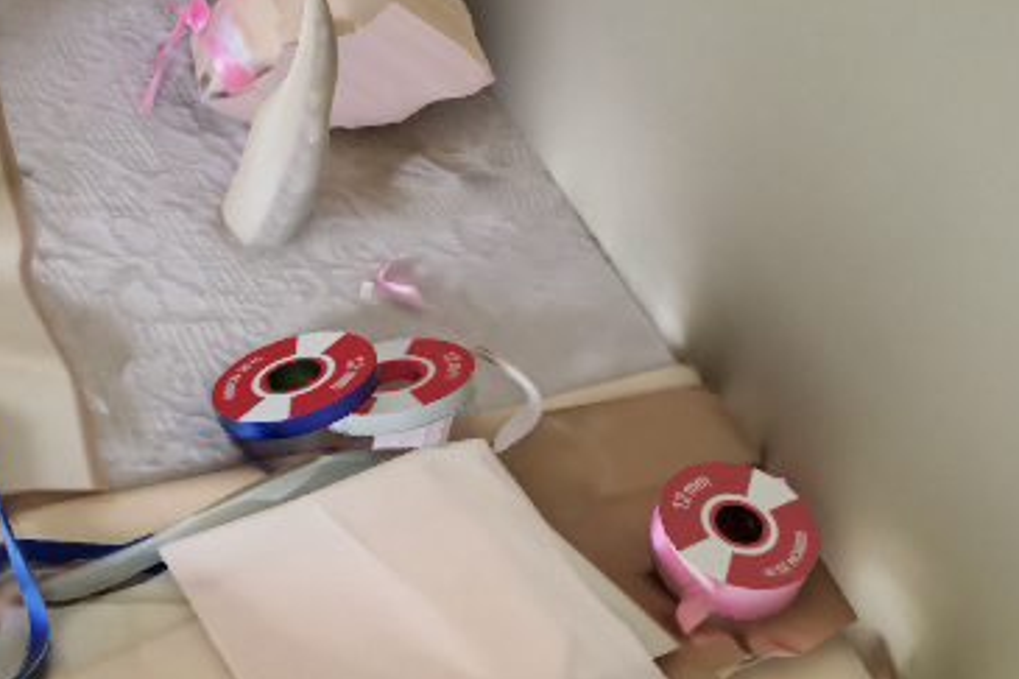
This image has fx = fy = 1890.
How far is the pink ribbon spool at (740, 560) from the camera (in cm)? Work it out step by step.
Real size ≈ 9.5 cm
Endpoints: (697, 464), (766, 616)
Size in pixels = √((766 − 697)² + (616 − 464)²) = 167 px
Distance = focal length × real size ÷ size in pixels = 1890 × 9.5 ÷ 167 = 107.5 cm
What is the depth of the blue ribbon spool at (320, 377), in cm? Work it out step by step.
Real size ≈ 9.2 cm
Endpoints: (218, 411), (376, 359)
Size in pixels = √((376 − 218)² + (411 − 359)²) = 166 px
Distance = focal length × real size ÷ size in pixels = 1890 × 9.2 ÷ 166 = 104.7 cm
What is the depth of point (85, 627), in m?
0.93
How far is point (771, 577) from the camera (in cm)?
100.3
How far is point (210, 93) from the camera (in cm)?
122.8
